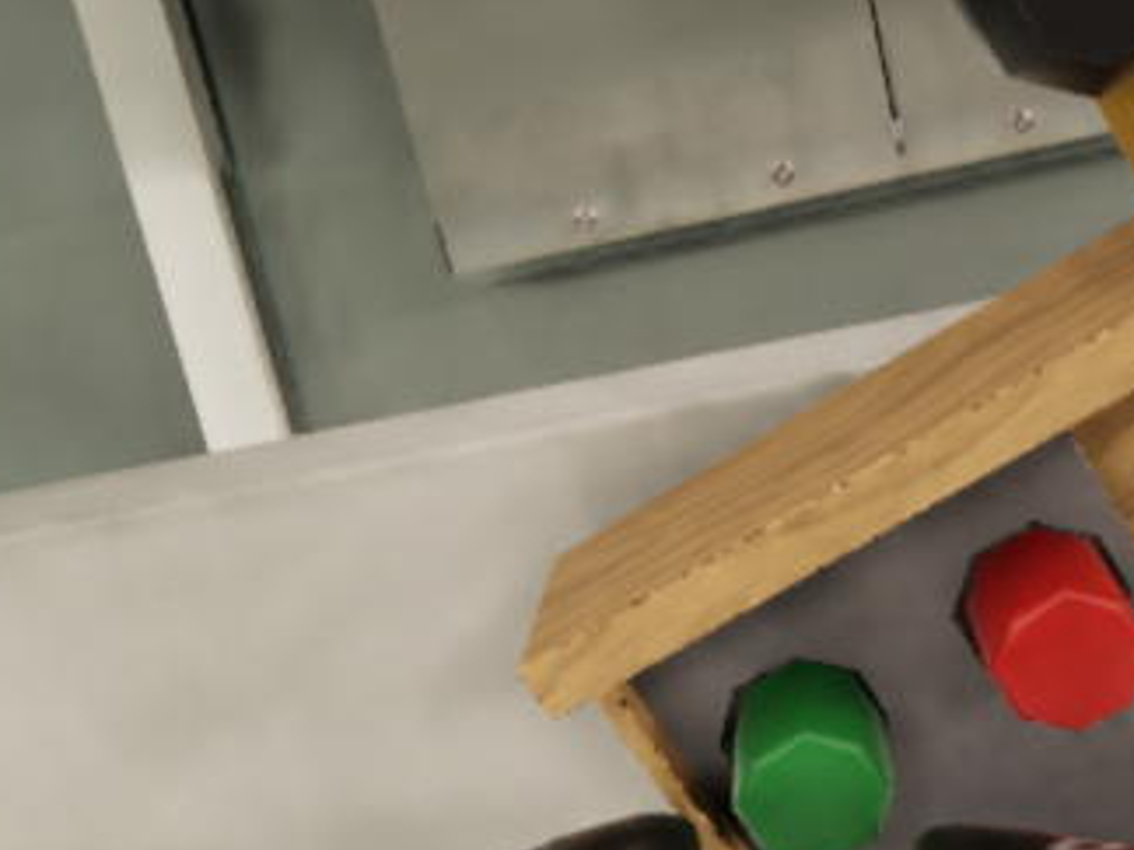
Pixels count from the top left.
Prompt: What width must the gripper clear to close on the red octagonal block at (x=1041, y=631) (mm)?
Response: 18 mm

